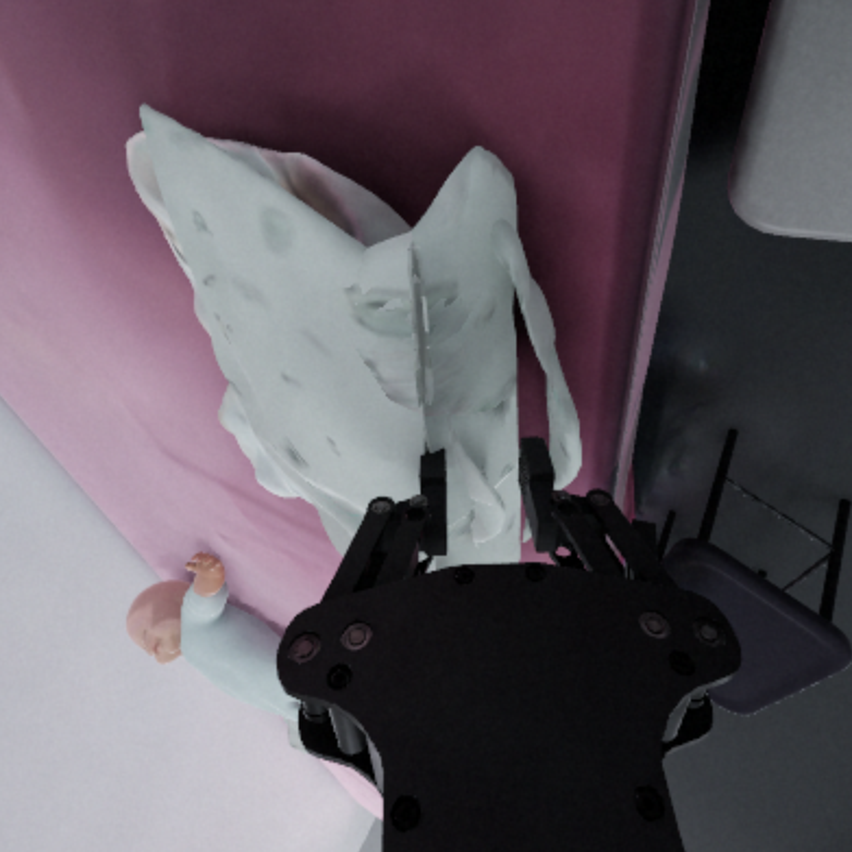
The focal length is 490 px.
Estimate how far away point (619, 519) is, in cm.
12.7
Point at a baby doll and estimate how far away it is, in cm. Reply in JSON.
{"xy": [205, 639], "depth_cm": 68.7}
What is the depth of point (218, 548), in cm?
59.2
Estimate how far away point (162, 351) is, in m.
0.333
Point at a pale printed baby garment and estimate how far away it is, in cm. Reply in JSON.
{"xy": [382, 343], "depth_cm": 12.4}
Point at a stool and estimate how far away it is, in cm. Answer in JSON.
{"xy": [794, 659], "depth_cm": 78.0}
